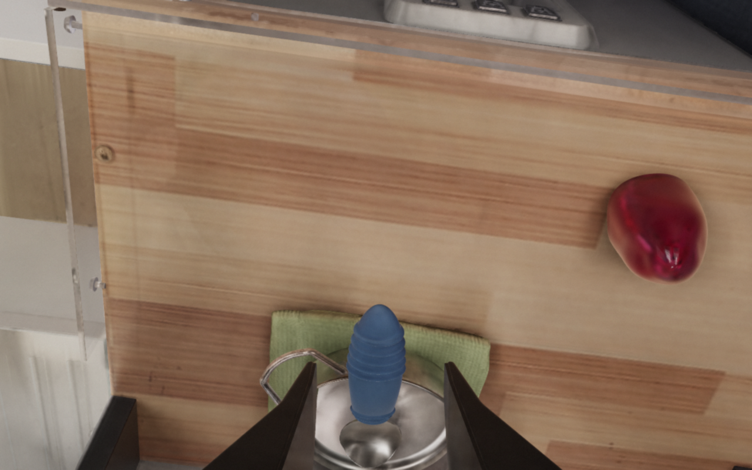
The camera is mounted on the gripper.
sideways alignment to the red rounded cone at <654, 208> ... right: 10.8cm
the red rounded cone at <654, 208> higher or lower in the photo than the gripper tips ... higher
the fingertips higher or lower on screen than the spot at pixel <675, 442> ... higher
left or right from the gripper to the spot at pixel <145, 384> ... left
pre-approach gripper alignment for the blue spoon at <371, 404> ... left: 0.3cm, down: 4.5cm
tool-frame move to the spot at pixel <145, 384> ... left: 12.1cm, down: 6.4cm, forward: 13.0cm
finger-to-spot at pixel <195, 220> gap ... 13.3cm
